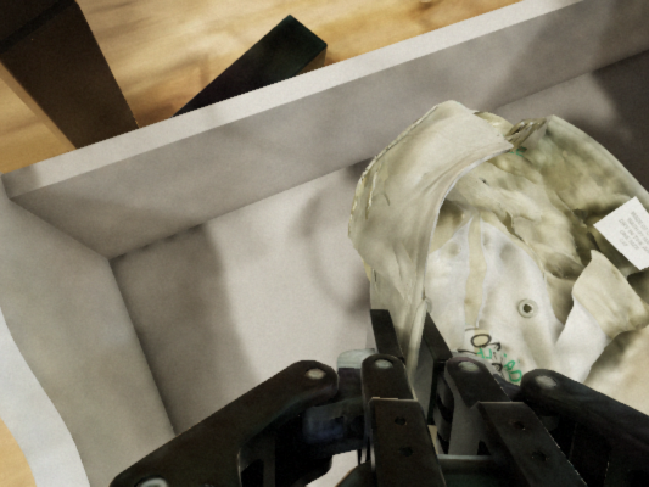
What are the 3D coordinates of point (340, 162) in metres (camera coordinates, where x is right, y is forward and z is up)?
(0.011, 0.326, 0.057)

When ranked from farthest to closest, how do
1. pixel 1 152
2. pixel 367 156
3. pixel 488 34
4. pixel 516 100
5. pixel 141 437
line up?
pixel 1 152
pixel 516 100
pixel 367 156
pixel 488 34
pixel 141 437

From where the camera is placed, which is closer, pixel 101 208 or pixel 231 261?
pixel 101 208

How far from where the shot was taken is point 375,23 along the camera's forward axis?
31.27 inches

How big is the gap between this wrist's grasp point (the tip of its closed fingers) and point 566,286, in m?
0.113

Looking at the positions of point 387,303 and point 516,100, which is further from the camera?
point 516,100

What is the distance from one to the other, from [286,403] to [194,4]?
2.679ft

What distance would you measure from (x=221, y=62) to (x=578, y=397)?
746mm

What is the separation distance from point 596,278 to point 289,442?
6.78 inches

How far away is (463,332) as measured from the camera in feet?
0.667

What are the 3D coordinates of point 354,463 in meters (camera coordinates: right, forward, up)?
(0.019, 0.285, -0.135)

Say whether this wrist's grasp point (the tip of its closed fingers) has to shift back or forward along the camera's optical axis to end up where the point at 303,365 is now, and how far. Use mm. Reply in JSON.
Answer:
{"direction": "back", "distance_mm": 49}

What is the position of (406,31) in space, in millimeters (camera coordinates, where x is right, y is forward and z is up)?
(141, 797, 367)

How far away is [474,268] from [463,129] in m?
0.065

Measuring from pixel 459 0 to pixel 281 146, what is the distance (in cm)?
73.2

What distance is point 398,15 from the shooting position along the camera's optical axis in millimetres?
804

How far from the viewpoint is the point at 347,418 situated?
0.117 m

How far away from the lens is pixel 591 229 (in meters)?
0.241

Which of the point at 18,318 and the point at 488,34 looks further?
the point at 488,34

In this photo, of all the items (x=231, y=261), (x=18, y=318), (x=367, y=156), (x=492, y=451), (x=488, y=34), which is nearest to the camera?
(x=492, y=451)

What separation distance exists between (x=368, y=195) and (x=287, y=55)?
0.469 metres

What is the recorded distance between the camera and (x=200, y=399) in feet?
0.938

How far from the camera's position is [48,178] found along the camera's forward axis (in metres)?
0.198

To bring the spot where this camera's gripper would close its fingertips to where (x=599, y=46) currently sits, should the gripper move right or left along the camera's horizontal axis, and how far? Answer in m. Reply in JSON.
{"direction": "right", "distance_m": 0.179}

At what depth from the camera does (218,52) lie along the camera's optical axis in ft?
2.451

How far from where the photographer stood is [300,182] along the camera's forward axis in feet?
1.071

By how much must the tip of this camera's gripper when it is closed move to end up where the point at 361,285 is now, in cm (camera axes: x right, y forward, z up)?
(-0.1, 14.6, 0.5)
